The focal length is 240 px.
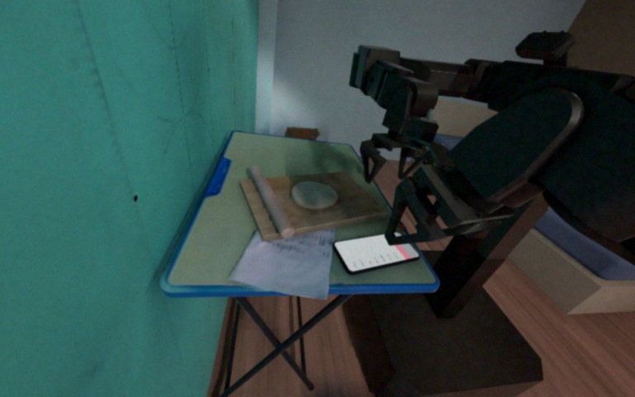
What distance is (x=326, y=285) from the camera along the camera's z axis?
0.374 metres

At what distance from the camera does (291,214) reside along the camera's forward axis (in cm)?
48.2

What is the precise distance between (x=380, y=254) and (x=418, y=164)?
228 mm

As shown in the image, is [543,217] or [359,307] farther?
[543,217]

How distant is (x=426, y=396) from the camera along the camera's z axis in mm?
731

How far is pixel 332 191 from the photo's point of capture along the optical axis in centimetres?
56.5

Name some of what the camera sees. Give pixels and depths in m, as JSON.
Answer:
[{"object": "flat round white dough", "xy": [312, 189], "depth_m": 0.557}, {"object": "printed paper sheet", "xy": [276, 272], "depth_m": 0.379}, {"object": "rolling pin", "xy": [275, 208], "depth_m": 0.449}, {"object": "smartphone", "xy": [355, 259], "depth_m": 0.423}]

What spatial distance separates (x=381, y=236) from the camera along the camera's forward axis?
0.487m

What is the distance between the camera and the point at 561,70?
1.594ft

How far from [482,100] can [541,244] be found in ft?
4.693

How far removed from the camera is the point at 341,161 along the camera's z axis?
793 mm

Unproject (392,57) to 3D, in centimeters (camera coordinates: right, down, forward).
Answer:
(18.1, -34.1, 57.2)

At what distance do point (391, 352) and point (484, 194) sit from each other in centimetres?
82.4

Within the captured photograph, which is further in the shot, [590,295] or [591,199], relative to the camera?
[590,295]

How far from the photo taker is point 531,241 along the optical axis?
5.269 ft

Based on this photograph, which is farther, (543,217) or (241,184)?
(543,217)

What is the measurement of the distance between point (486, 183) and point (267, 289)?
0.303m

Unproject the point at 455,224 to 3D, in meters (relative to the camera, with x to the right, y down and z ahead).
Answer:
(0.118, 0.022, 0.202)
